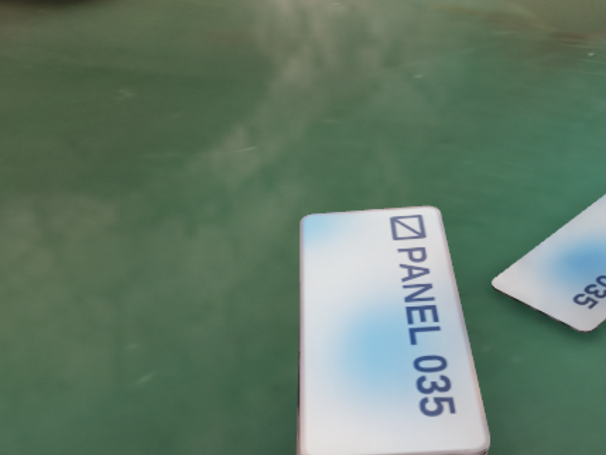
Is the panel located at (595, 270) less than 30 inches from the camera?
yes

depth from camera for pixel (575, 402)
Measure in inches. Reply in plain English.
It's about 10.2 inches away.

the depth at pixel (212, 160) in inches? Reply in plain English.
Roughly 15.1 inches from the viewpoint.

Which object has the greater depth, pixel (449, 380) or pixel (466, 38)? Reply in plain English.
Pixel (466, 38) lies farther out.

